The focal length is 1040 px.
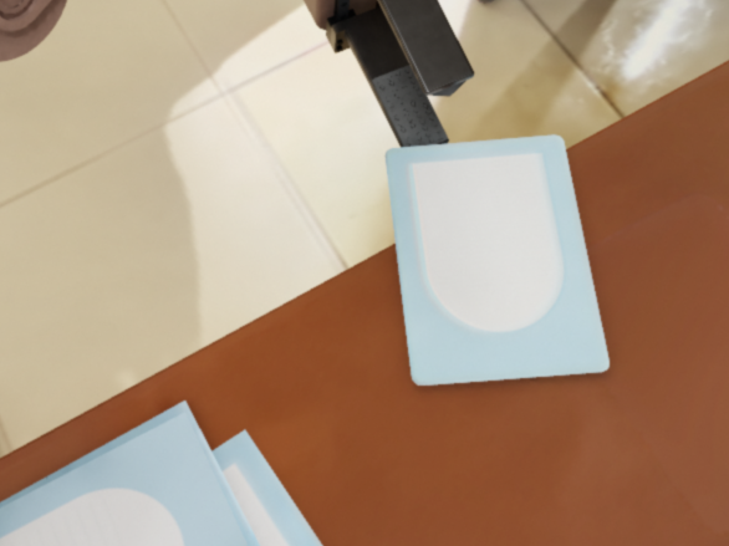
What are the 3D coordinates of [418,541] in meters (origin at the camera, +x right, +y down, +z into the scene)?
(0.024, 0.121, 0.485)

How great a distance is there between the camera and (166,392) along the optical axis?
518 millimetres

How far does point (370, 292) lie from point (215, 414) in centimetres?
9.8

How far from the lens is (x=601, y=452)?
50.0cm

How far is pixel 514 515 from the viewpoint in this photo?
1.605 ft

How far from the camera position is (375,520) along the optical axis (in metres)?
0.49

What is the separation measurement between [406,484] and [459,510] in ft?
0.09

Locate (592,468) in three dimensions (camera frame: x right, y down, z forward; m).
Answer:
(0.106, 0.090, 0.497)

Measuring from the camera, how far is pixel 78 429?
511 mm

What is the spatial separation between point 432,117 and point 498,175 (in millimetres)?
52

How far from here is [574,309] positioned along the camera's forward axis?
52.8 cm

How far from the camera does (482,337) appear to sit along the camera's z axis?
523 mm

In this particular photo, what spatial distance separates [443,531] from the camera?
1.598 ft

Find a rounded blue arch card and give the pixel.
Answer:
(525,280)
